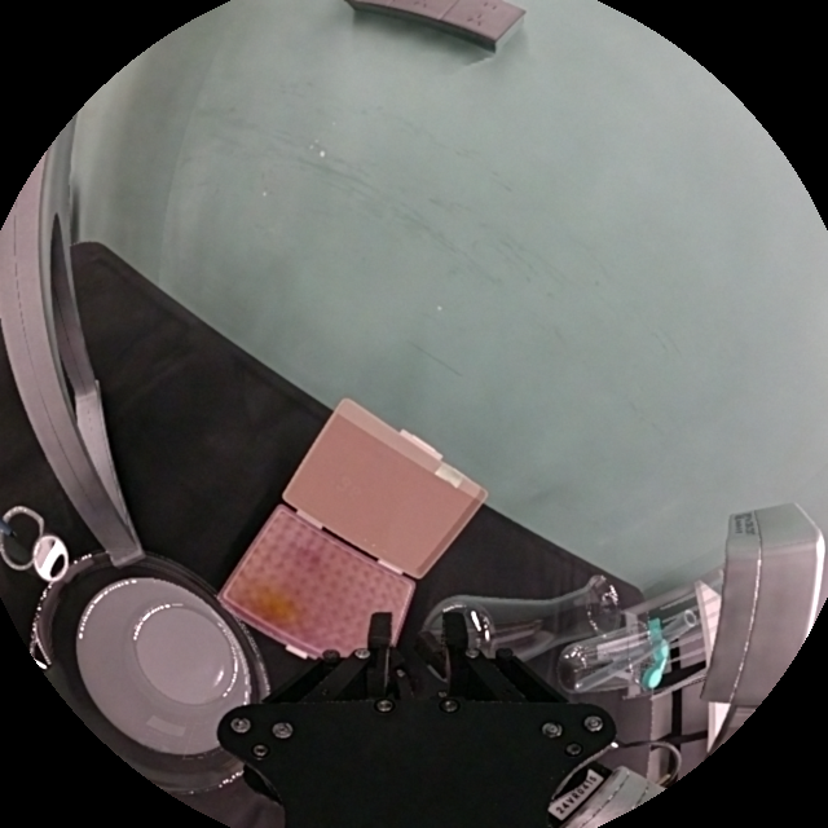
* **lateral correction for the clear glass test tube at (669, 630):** right
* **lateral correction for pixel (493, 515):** right
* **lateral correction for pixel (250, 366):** left
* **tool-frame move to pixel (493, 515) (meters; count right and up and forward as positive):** (0.094, -0.016, 0.250)
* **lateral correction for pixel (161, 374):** left
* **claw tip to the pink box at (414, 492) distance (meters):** 0.112
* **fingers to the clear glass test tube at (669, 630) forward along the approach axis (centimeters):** 5.8
